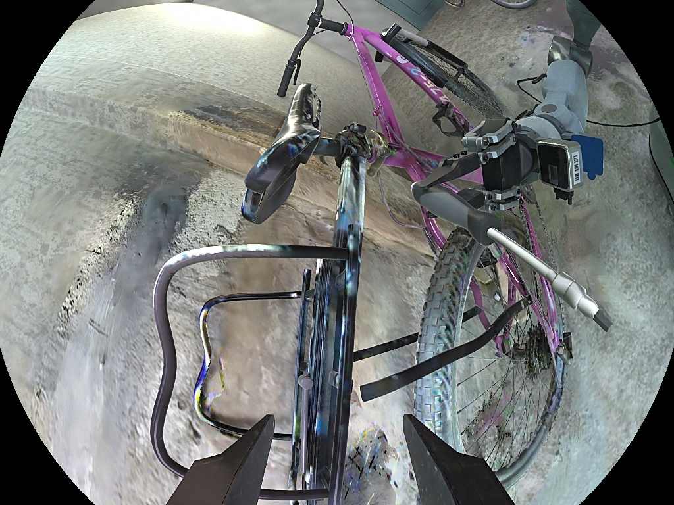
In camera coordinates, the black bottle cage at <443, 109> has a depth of 52.0cm.
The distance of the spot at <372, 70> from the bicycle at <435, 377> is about 59.0cm.
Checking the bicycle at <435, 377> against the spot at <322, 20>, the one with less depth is the bicycle at <435, 377>.
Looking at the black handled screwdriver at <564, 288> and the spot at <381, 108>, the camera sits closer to the black handled screwdriver at <564, 288>.
